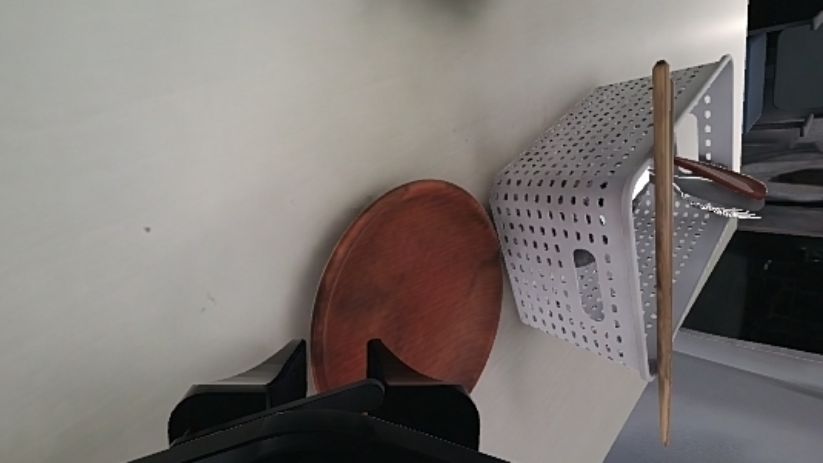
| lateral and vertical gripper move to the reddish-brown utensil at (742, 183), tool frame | right by 33 centimetres, then up by 7 centimetres |
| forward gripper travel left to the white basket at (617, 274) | 7 centimetres |
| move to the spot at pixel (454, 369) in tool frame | right by 7 centimetres, then down by 5 centimetres, then forward by 8 centimetres |
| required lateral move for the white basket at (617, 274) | right |
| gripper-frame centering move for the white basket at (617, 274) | right by 16 centimetres, then up by 2 centimetres |
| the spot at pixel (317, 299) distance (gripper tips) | 3 centimetres |
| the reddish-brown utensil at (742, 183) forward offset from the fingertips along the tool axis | 18 centimetres |
